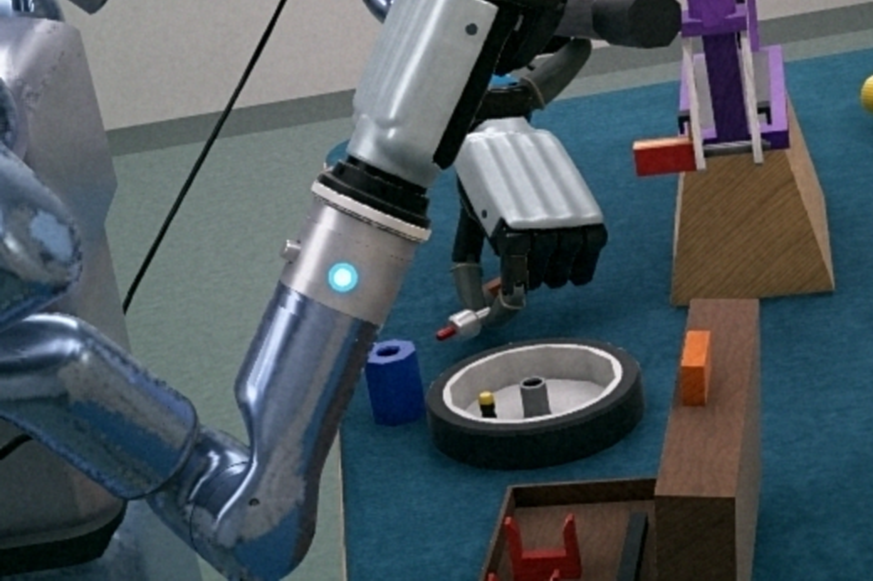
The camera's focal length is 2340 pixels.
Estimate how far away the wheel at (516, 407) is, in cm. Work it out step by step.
Real span ≈ 13.7 cm
Endpoints: (428, 422), (642, 386)
Apparent span = √((642 - 428)² + (422 - 386)²) = 217 px
Distance = focal length · real span / apparent span = 2340 · 13.7 / 217 = 147.7 cm
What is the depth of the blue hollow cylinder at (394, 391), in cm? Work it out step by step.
Real span ≈ 5.7 cm
Endpoints: (386, 340), (400, 424)
Apparent span = √((400 - 386)² + (424 - 340)²) = 85 px
Distance = focal length · real span / apparent span = 2340 · 5.7 / 85 = 156.9 cm
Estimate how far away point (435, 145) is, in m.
1.13
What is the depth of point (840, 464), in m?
1.40
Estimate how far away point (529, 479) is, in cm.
143.9
